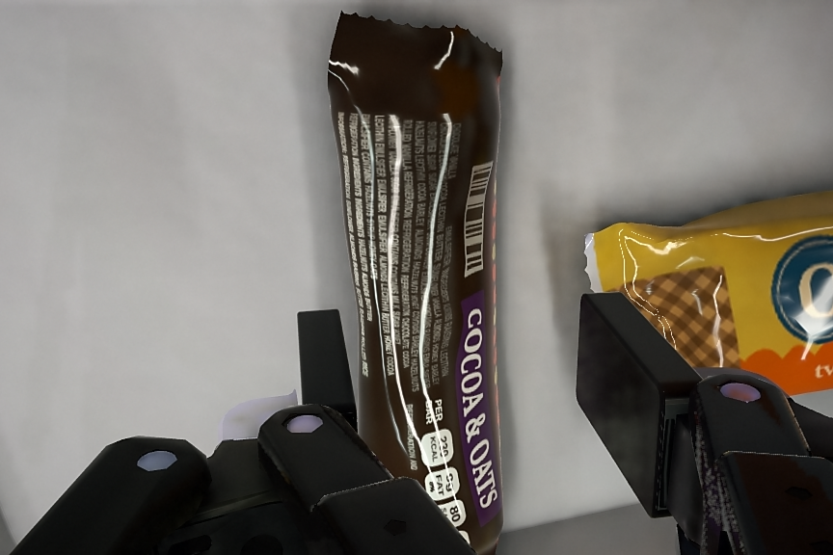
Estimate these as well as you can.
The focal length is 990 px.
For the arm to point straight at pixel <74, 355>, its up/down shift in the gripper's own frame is 24 millimetres down.
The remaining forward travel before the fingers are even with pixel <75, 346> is 56 millimetres.
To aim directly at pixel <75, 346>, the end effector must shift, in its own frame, down.
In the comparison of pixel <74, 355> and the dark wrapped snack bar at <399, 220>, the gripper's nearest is the dark wrapped snack bar at <399, 220>.
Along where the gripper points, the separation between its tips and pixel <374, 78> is 35 millimetres.
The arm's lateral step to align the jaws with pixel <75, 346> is 78 millimetres left.
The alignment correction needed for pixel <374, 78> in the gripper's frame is 11 millimetres left and 42 millimetres up.
